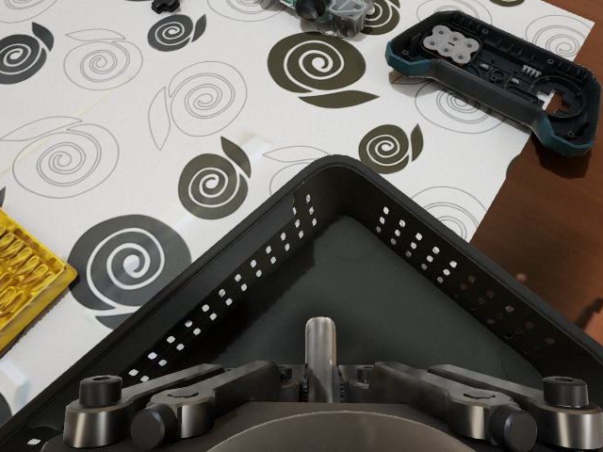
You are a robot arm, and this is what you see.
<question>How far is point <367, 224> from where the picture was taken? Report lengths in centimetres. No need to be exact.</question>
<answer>I'd estimate 27 cm.</answer>
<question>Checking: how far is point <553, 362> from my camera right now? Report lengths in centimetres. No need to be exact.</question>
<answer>22 cm.</answer>
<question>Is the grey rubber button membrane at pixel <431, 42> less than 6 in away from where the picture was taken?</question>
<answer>No</answer>
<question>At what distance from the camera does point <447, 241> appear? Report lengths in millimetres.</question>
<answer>The camera is 222 mm from point <447, 241>.</answer>
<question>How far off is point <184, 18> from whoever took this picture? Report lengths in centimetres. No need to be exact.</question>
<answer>Point <184, 18> sits about 37 cm away.</answer>
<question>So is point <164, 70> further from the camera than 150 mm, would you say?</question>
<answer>Yes</answer>
